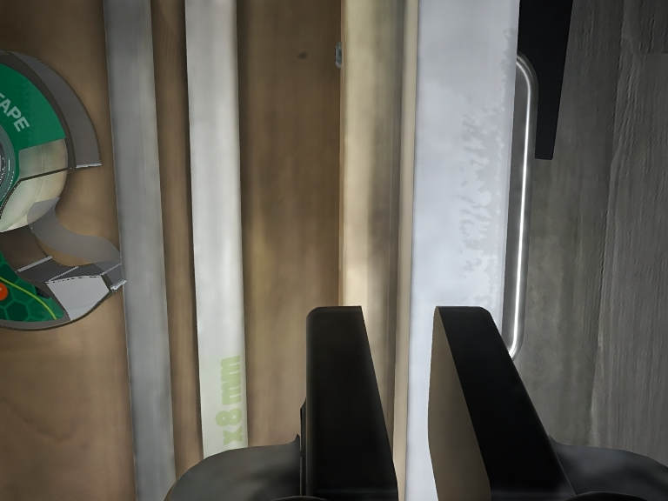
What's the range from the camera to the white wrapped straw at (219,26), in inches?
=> Its depth is about 8 inches.
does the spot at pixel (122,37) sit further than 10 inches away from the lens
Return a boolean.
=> False
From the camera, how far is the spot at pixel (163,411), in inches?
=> Approximately 9 inches.
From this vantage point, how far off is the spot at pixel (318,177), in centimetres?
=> I'd estimate 22 centimetres.
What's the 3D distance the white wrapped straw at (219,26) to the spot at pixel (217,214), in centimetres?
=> Roughly 6 centimetres.
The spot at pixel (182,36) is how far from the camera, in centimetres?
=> Maybe 21 centimetres.
